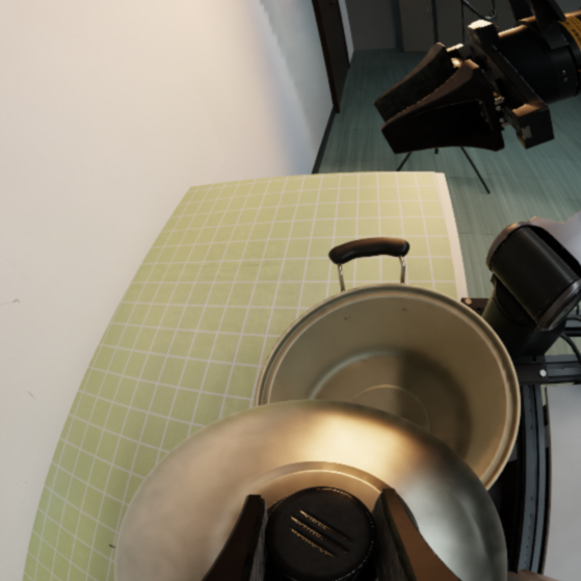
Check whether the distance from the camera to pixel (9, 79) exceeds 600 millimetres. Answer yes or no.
No
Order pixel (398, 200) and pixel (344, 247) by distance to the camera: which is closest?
Pixel (344, 247)
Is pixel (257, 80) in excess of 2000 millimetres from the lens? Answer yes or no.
No
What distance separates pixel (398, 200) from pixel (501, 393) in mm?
Approx. 424 millimetres
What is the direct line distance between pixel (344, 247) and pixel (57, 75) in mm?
Approx. 543 millimetres
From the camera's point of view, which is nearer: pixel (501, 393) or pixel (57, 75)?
Pixel (501, 393)
